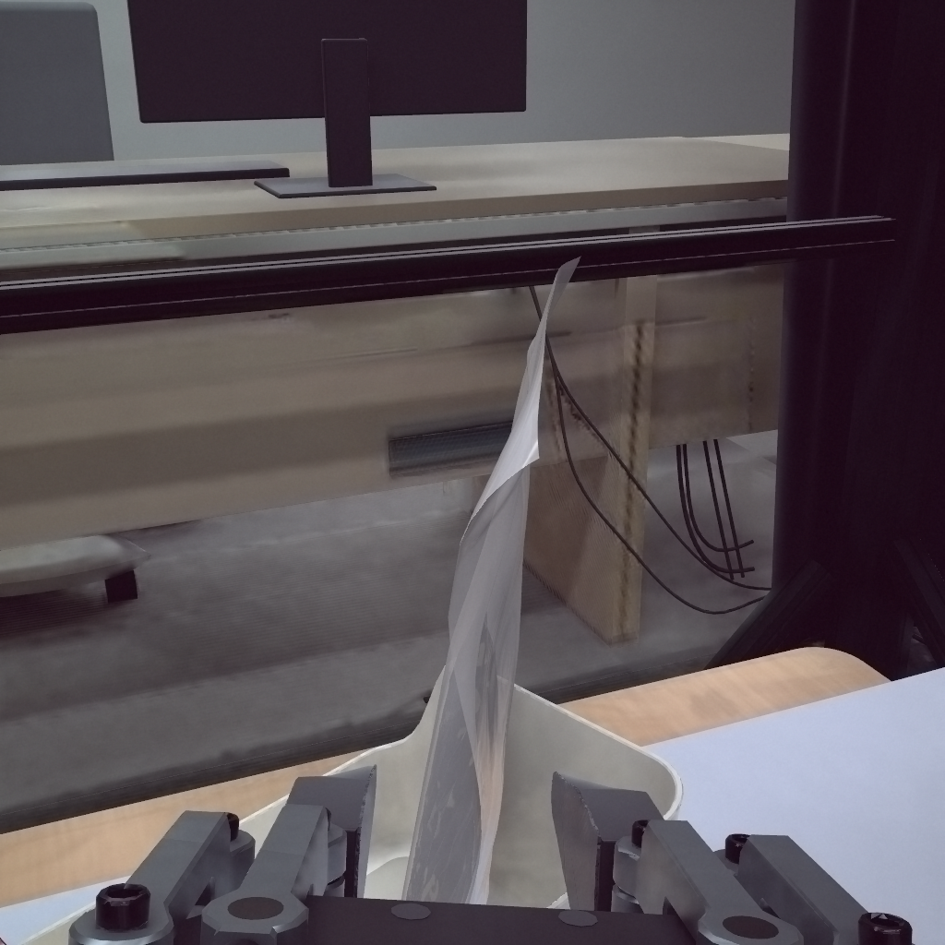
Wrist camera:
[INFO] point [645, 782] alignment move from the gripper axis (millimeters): 63 to the right, then 39 down
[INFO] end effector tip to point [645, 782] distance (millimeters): 154
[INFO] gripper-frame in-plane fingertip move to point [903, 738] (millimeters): 214 to the right, then 65 down
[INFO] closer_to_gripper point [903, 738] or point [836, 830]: point [836, 830]
